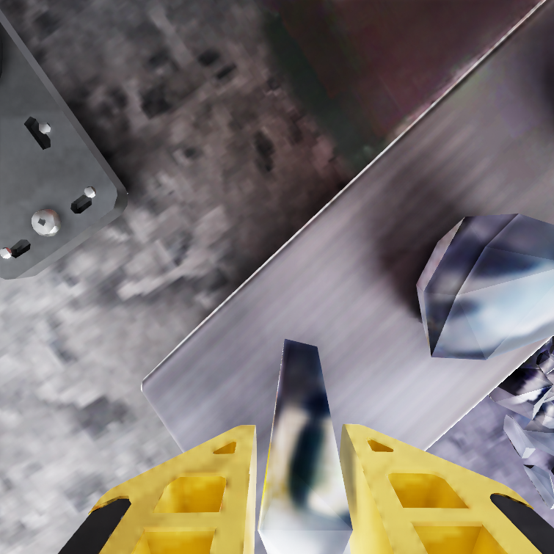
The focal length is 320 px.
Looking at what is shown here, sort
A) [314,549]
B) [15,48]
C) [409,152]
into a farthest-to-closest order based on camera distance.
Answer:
[15,48]
[409,152]
[314,549]

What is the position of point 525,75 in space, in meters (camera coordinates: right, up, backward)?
(0.074, 0.059, -0.094)

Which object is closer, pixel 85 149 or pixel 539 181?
pixel 539 181

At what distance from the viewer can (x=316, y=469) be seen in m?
0.07

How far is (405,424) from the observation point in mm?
101

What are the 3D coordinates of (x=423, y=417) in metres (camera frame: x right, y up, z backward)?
(0.047, -0.045, -0.101)

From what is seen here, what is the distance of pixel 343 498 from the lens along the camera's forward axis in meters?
0.07

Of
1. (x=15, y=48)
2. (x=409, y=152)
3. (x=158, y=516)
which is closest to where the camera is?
(x=158, y=516)

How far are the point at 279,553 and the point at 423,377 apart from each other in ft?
0.20

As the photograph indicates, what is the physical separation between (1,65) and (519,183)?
205 millimetres

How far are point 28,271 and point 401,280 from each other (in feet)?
0.53

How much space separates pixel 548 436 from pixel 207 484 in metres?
0.19

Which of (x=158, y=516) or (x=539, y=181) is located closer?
(x=158, y=516)

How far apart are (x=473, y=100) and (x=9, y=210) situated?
185 mm

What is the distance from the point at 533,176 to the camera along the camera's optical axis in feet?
0.32

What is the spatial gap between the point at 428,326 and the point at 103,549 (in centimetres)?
7.8

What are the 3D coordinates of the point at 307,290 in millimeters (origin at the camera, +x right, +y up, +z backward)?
(9, -4, -97)

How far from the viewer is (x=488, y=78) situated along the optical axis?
0.09 meters

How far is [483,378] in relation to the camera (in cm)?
10.0

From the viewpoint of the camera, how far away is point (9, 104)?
138mm

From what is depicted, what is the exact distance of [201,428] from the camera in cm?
9.9

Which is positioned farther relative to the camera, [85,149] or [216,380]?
[85,149]

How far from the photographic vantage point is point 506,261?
70mm
